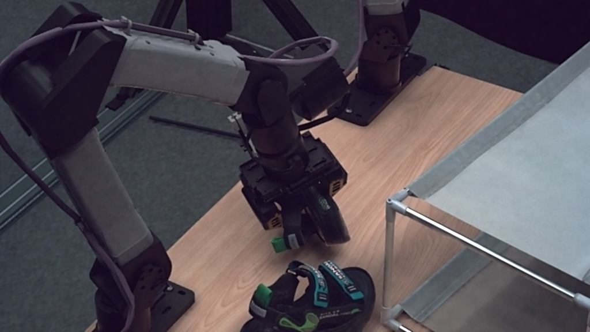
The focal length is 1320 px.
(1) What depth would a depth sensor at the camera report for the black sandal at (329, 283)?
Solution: ~1.61 m.
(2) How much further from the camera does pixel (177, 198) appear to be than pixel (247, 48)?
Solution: ~1.30 m.
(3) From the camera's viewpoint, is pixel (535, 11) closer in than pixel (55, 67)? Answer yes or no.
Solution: No.
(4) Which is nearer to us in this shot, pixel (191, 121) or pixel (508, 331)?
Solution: Pixel (508, 331).
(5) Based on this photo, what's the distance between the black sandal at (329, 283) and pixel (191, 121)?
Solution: ~1.42 m.
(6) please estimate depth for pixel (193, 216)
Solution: ~2.72 m.
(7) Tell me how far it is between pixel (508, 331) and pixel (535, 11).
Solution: ~1.71 m.
